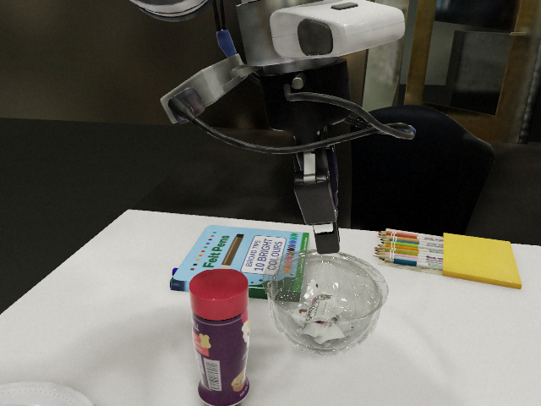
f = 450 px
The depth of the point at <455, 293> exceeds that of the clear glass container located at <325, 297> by 16.1 cm.
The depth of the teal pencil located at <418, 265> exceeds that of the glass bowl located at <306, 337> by 18.6 cm.
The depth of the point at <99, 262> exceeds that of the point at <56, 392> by 23.4 cm.
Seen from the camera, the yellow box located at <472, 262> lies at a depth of 62.7 cm.
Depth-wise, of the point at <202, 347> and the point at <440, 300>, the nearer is the point at <202, 347>.
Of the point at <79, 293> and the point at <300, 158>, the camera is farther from the point at <79, 293>.
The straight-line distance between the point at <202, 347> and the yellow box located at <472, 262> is 41.9 cm.
